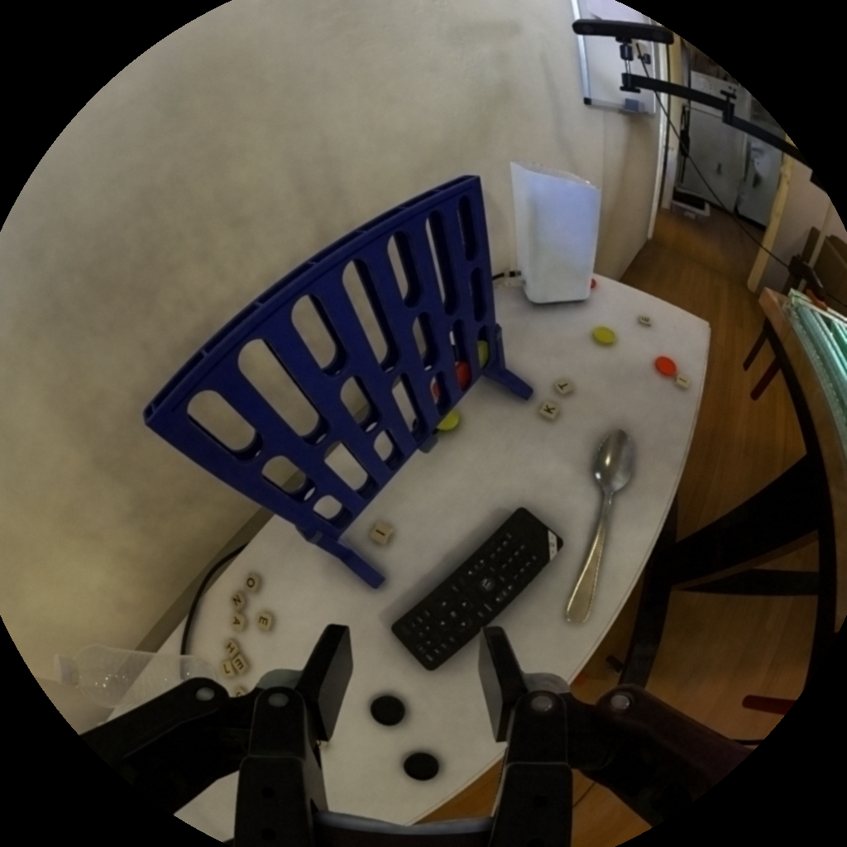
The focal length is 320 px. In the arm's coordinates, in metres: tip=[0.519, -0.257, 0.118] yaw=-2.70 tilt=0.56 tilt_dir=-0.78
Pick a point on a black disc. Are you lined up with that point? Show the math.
Black disc: pixel (385, 712)
Where the gripper would land: (459, 627)
Gap right in the picture: about -0.071 m
Gap up in the picture: about -0.089 m
Picture right, in the arm's axes = (cos(yaw), sin(yaw)) = (cos(-2.70), sin(-2.70)) = (-0.904, -0.427)
Picture up, in the arm's axes = (-sin(yaw), cos(yaw)) = (0.427, -0.904)
Move = gap right * picture right + gap up * picture up = -0.071 * (-0.904, -0.427) + (-0.089) * (0.427, -0.904) = (0.026, 0.111) m
New position = tip + move = (0.519, -0.257) + (0.026, 0.111) = (0.545, -0.146) m
Distance to move = sqrt(0.026^2 + 0.111^2) = 0.114 m
Lined up (within 0.02 m)? 0.114 >= 0.02, so no
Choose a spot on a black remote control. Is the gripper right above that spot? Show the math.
Black remote control: pixel (500, 568)
Where the gripper would land: (459, 627)
Gap right in the picture: about 0.035 m
Gap up in the picture: about 0.049 m
Picture right, in the arm's axes = (cos(yaw), sin(yaw)) = (cos(-2.70), sin(-2.70)) = (-0.904, -0.427)
Picture up, in the arm's axes = (-sin(yaw), cos(yaw)) = (0.427, -0.904)
Move = gap right * picture right + gap up * picture up = 0.035 * (-0.904, -0.427) + 0.049 * (0.427, -0.904) = (-0.011, -0.059) m
New position = tip + move = (0.519, -0.257) + (-0.011, -0.059) = (0.508, -0.316) m
Distance to move = sqrt((-0.011)^2 + (-0.059)^2) = 0.060 m
Lined up (within 0.02 m)? 0.060 >= 0.02, so no
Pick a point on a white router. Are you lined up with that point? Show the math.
White router: pixel (565, 221)
Where the gripper would land: (459, 627)
Gap right in the picture: about 0.179 m
Gap up in the picture: about 0.405 m
Picture right, in the arm's axes = (cos(yaw), sin(yaw)) = (cos(-2.70), sin(-2.70)) = (-0.904, -0.427)
Picture up, in the arm's axes = (-sin(yaw), cos(yaw)) = (0.427, -0.904)
Move = gap right * picture right + gap up * picture up = 0.179 * (-0.904, -0.427) + 0.405 * (0.427, -0.904) = (0.011, -0.443) m
New position = tip + move = (0.519, -0.257) + (0.011, -0.443) = (0.530, -0.700) m
Distance to move = sqrt(0.011^2 + (-0.443)^2) = 0.443 m
Lined up (within 0.02 m)? 0.443 >= 0.02, so no
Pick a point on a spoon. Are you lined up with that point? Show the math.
Spoon: pixel (617, 457)
Where the gripper would land: (459, 627)
Gap right in the picture: about 0.173 m
Gap up in the picture: about 0.145 m
Picture right, in the arm's axes = (cos(yaw), sin(yaw)) = (cos(-2.70), sin(-2.70)) = (-0.904, -0.427)
Picture up, in the arm's axes = (-sin(yaw), cos(yaw)) = (0.427, -0.904)
Move = gap right * picture right + gap up * picture up = 0.173 * (-0.904, -0.427) + 0.145 * (0.427, -0.904) = (-0.094, -0.205) m
New position = tip + move = (0.519, -0.257) + (-0.094, -0.205) = (0.425, -0.462) m
Distance to move = sqrt((-0.094)^2 + (-0.205)^2) = 0.226 m
Lined up (within 0.02 m)? 0.226 >= 0.02, so no
